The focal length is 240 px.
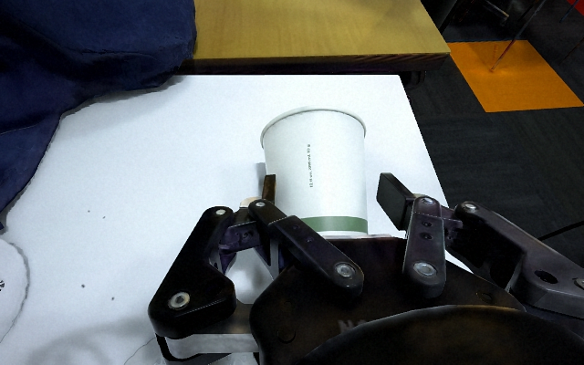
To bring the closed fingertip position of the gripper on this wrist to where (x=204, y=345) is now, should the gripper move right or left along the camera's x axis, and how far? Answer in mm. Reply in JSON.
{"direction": "left", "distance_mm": 50}

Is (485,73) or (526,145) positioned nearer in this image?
(526,145)

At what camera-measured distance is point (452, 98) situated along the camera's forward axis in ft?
4.374

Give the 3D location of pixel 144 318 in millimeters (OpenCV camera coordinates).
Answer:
(-109, 100, 178)

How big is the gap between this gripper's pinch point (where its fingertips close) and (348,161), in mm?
23

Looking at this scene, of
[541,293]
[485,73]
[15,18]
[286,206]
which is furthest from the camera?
[485,73]

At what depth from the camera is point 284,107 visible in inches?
11.02

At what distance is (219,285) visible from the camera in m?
0.078

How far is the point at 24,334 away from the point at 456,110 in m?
1.622

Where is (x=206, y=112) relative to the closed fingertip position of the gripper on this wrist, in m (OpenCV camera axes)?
(-0.120, -0.078, 0.096)

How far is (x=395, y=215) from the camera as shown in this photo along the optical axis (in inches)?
5.64

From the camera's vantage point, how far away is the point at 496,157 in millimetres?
1160

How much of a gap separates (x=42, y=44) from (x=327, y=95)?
282mm

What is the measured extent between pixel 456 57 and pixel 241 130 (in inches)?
70.65

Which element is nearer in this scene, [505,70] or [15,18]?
[15,18]

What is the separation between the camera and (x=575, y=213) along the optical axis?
1043 mm

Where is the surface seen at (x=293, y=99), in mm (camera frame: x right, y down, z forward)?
(2, -99, 287)

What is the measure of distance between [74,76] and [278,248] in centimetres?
29.0

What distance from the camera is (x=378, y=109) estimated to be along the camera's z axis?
286 millimetres

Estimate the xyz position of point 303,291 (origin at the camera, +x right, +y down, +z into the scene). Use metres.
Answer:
(0.004, 0.034, 0.076)

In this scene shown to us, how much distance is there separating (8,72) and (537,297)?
1.366 ft

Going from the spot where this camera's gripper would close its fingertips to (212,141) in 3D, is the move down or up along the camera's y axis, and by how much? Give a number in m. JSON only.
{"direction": "up", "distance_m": 0.042}

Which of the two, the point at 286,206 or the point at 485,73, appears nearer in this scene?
the point at 286,206

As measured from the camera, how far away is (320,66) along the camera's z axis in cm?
33.4

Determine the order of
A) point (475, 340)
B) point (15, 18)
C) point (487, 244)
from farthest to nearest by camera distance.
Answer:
point (15, 18)
point (487, 244)
point (475, 340)

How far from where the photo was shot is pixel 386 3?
386mm

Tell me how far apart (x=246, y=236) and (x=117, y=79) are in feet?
0.846
